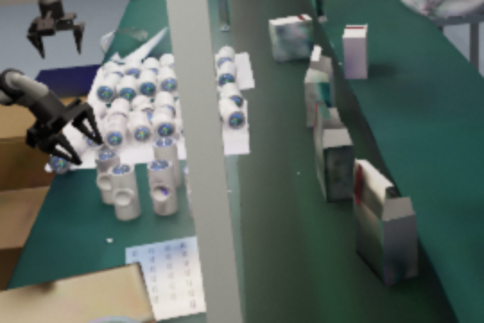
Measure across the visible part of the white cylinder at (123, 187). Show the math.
Real size ≈ 11.1 cm
Opposite edges: (120, 163), (129, 220)
Size in pixels = sqrt((129 - 120)^2 + (220 - 163)^2) = 58 px
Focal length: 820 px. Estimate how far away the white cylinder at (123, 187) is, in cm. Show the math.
Depth = focal length * real size / size in pixels = 820 * 11.1 / 58 = 156.9 cm
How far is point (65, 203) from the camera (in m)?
1.628
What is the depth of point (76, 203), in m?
1.624
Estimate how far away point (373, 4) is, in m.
2.879
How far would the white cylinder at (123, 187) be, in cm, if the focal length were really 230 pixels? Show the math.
Depth = focal length * real size / size in pixels = 230 * 11.1 / 58 = 44.0 cm
